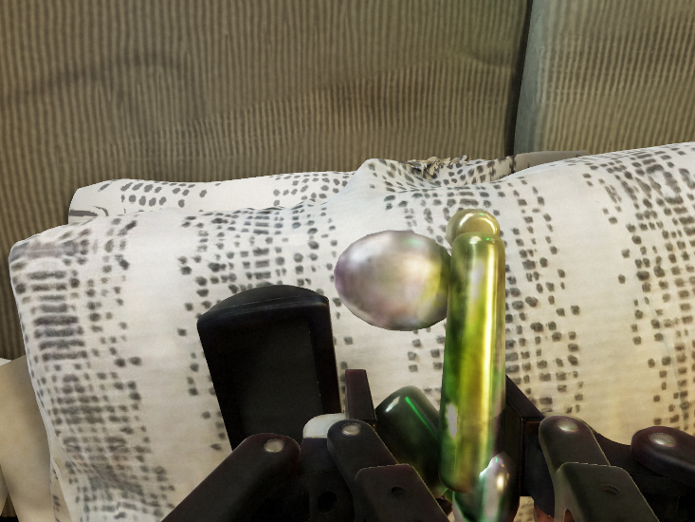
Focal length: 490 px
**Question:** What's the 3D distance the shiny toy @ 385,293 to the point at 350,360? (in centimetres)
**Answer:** Roughly 12.6 cm.

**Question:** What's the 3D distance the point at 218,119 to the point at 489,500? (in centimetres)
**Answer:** Roughly 36.1 cm.

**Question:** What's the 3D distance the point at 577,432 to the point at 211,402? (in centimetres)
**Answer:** Roughly 19.9 cm.

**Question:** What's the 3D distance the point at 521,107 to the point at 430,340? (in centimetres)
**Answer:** Roughly 26.8 cm.

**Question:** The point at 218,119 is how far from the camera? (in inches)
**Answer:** Depth: 15.9 in.

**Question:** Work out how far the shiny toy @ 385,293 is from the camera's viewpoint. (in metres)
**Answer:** 0.140 m from the camera.

